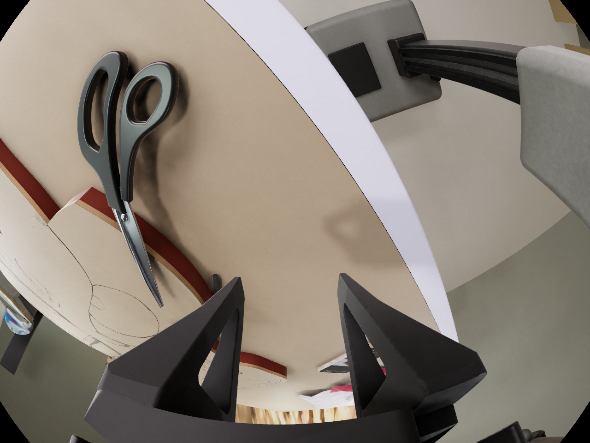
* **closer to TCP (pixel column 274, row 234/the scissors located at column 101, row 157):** pixel column 274, row 234
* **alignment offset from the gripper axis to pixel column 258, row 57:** left 1.7 cm and up 11.1 cm
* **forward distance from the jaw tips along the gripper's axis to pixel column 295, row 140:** 7.3 cm
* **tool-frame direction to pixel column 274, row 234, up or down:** down
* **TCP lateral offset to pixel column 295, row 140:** right 0.5 cm
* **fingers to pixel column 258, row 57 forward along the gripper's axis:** 6.3 cm
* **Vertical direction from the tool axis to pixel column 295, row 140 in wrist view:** up
